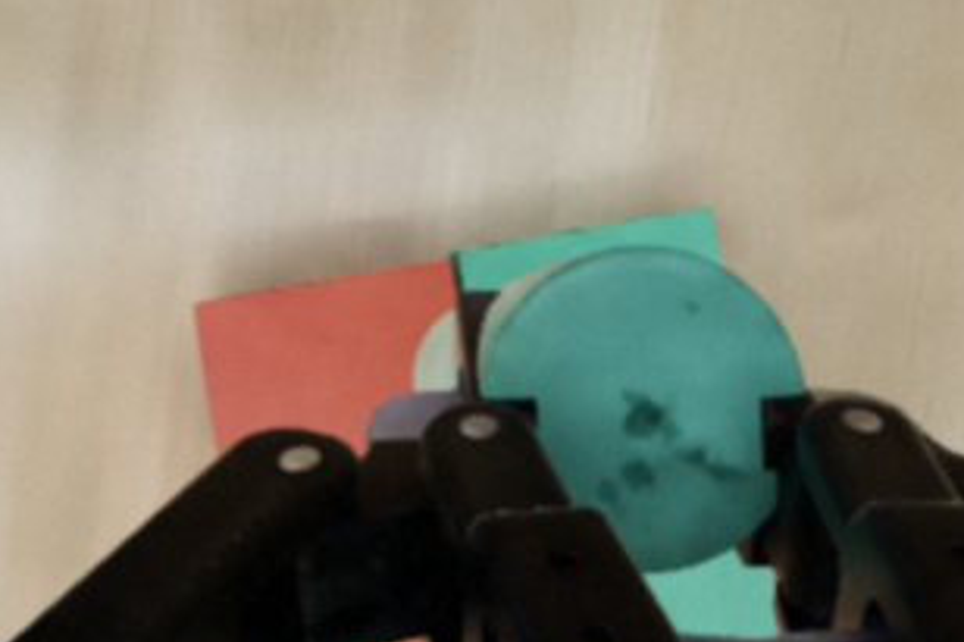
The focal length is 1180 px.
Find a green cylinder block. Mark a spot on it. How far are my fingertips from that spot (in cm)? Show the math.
Where the fingertips would meet: pixel (585, 350), depth ≈ 16.9 cm
Green cylinder block: pixel (677, 358), depth ≈ 13.5 cm
Ahead = object depth - fingertip depth = 13.5 - 16.9 = -3.4 cm
Right of the fingertips ≈ 0.6 cm
Down from the fingertips ≈ -0.1 cm
Total distance = √(ahead² + right² + down²) = √((-3.4)² + 0.6² + (-0.1)²) = 3.5 cm
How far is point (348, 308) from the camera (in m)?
0.336
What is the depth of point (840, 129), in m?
0.380
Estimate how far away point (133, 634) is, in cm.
9.0
